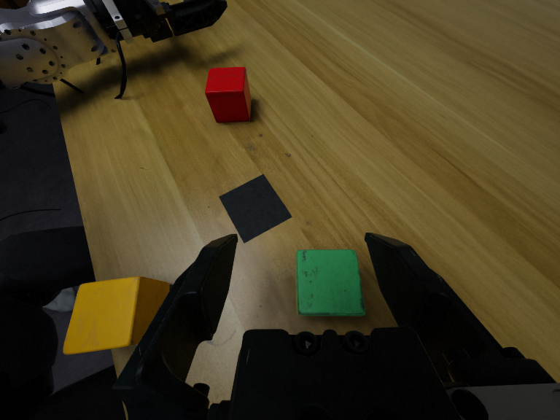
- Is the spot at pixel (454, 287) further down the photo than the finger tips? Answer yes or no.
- Yes.
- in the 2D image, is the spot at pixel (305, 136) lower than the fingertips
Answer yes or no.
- No.
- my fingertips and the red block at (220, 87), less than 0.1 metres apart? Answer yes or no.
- No.
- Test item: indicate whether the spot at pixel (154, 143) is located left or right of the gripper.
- Left.
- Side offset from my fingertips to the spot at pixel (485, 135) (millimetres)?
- Right: 206 millimetres.
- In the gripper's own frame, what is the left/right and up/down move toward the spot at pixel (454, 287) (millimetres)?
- Right: 124 millimetres / down: 59 millimetres.
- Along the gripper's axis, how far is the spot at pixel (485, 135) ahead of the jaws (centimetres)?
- 13.9 centimetres.
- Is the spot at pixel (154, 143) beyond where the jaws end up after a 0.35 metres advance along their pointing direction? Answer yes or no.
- No.
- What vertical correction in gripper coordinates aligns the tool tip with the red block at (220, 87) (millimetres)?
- Up: 80 millimetres.
